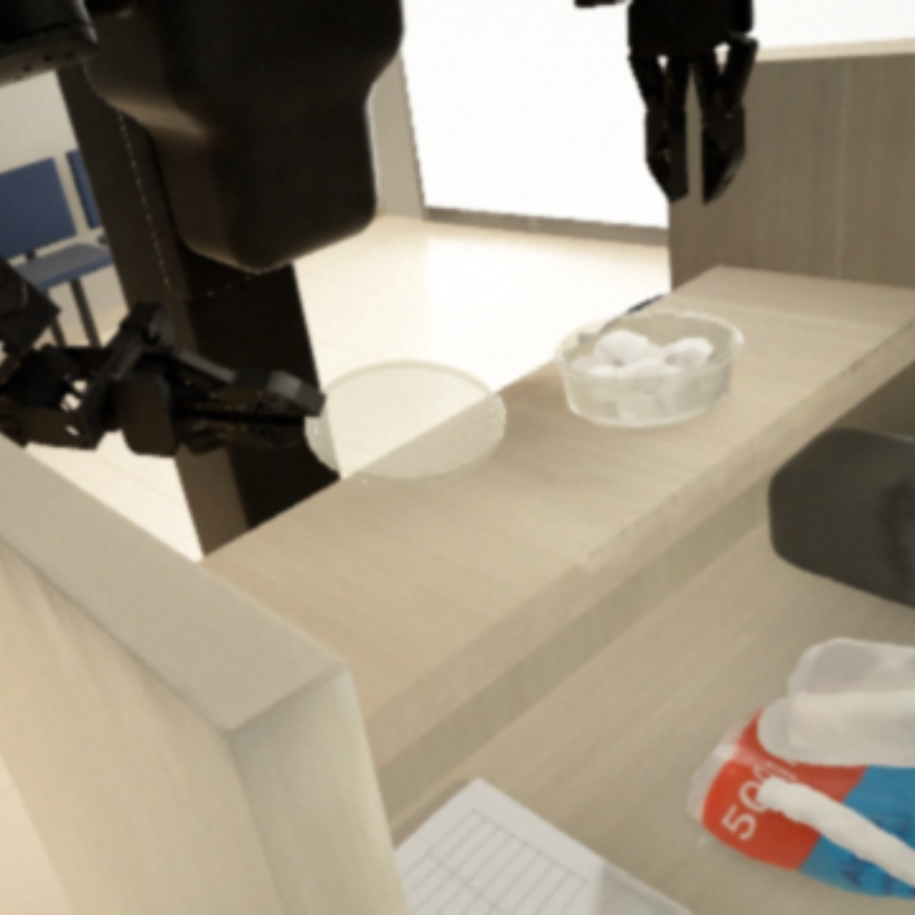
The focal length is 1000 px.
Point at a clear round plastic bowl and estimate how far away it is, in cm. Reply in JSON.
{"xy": [710, 379], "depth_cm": 81.1}
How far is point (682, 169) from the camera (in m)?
0.865
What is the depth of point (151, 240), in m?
1.090
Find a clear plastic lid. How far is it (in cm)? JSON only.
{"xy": [446, 430], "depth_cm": 77.3}
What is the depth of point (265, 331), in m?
1.150
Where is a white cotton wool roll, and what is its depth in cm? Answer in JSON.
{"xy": [842, 715], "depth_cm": 77.1}
